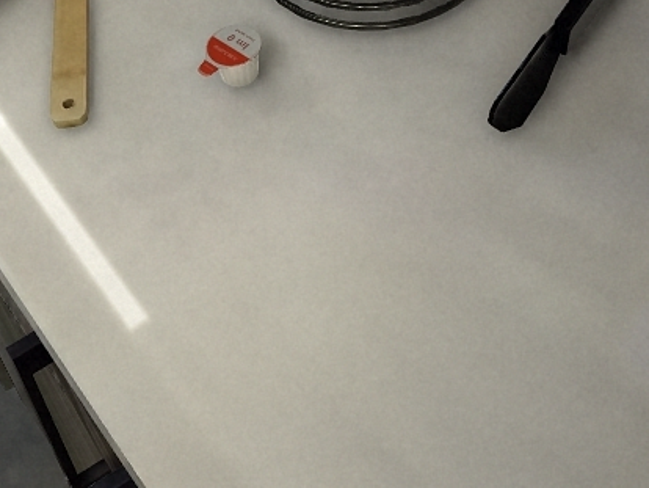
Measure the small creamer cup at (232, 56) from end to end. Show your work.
Actual size ~ 3.9 cm
Edge pixels: (224, 81), (244, 25)
Apparent size = sqrt((244 - 224)**2 + (81 - 25)**2) = 59 px
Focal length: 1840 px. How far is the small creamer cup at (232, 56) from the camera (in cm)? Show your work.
Distance from the camera = focal length * actual size / apparent size = 1840 * 3.9 / 59 = 121.6 cm
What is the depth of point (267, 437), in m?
1.05
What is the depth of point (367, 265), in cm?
110.4
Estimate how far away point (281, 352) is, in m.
1.08
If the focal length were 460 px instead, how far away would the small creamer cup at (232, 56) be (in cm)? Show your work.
Distance from the camera = focal length * actual size / apparent size = 460 * 3.9 / 59 = 30.4 cm
